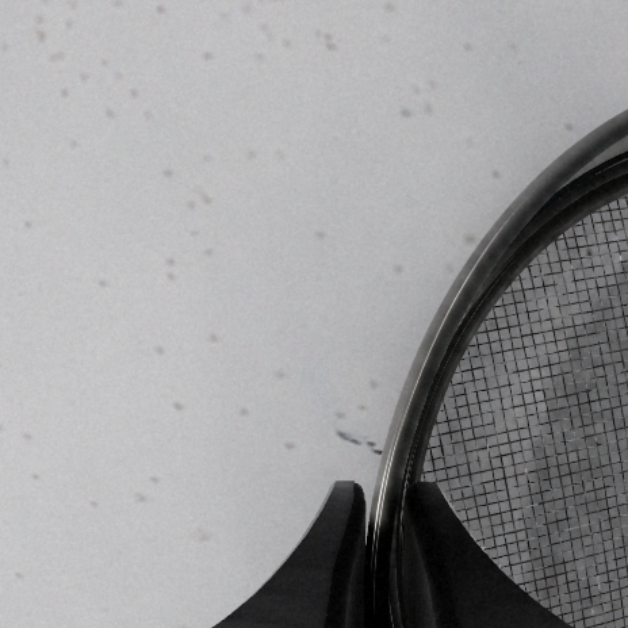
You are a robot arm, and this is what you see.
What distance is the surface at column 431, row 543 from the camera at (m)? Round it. It's 0.10 metres away.
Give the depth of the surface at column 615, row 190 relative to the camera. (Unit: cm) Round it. Estimated at 14 centimetres.
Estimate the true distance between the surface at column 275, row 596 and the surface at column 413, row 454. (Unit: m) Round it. roughly 0.07 metres
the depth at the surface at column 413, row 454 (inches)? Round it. It's 6 inches away.
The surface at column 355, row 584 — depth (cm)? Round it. It's about 10 centimetres away.
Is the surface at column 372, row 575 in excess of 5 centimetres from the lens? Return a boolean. True
